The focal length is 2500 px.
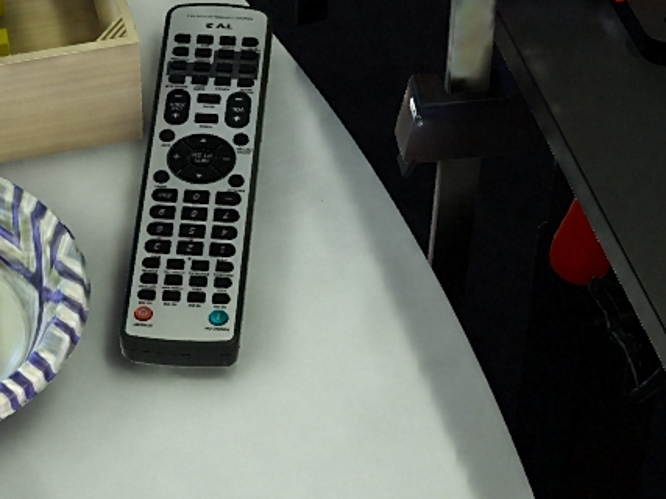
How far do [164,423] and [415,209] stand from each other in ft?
3.656

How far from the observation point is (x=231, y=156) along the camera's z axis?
1.097m

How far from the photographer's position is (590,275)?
3.565ft

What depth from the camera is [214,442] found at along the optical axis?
1.022 meters

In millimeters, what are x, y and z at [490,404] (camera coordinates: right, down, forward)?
(65, 64, 1038)

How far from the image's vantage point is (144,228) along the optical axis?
107.0 cm

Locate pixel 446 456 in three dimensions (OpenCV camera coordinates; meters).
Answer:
(0.046, 0.084, 1.020)

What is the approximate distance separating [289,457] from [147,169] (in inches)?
6.10

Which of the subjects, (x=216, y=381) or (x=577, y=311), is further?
(x=577, y=311)

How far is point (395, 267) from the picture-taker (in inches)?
42.79

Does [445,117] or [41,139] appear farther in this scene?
[41,139]

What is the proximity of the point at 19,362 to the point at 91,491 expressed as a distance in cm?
6.9

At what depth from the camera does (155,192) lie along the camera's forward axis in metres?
1.082

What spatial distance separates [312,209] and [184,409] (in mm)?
124

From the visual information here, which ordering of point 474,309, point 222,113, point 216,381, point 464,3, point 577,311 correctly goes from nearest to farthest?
point 464,3, point 216,381, point 222,113, point 577,311, point 474,309

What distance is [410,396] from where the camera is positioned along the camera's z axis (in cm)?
104.0

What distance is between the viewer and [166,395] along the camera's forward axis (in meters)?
1.038
